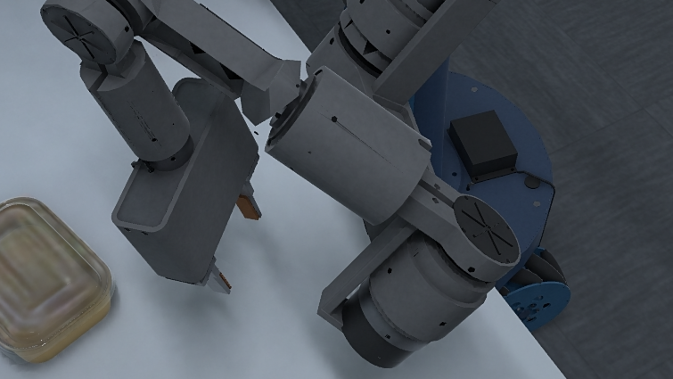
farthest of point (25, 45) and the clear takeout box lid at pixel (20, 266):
point (25, 45)
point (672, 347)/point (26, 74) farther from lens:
point (672, 347)
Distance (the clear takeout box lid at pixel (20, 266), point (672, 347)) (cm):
129.3
